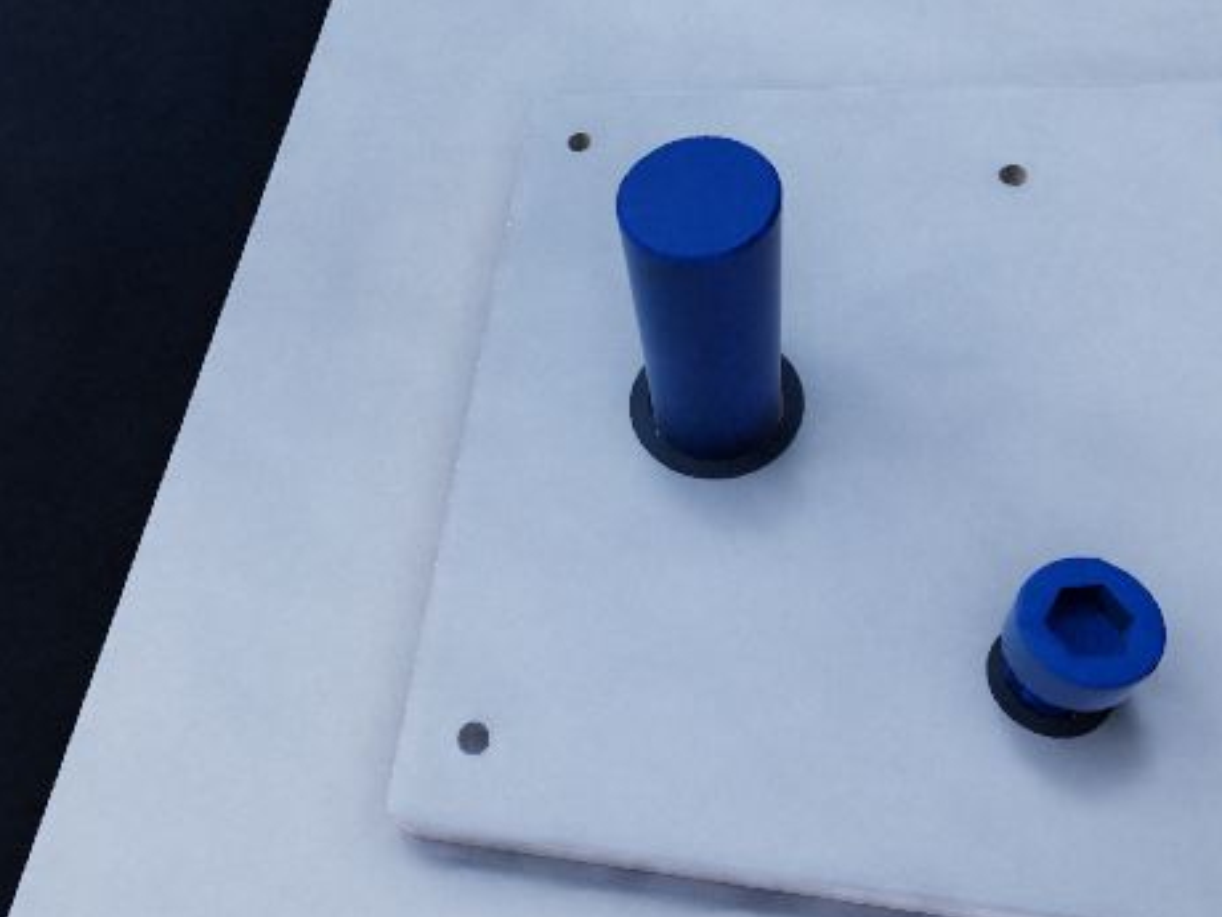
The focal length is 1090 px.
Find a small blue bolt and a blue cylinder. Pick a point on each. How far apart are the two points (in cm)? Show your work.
Small blue bolt: pixel (1063, 644), depth ≈ 10.0 cm
Blue cylinder: pixel (723, 386), depth ≈ 12.1 cm
Gap in the image plane ≈ 3.6 cm
Depth gap = 12.1 − 10.0 = 2.1 cm
Total distance = √(gap in the image plane² + depth gap²) = √(3.6² + 2.1²) = 4.2 cm
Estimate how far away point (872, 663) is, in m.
0.12
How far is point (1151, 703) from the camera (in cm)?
11.2
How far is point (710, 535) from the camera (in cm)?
13.1
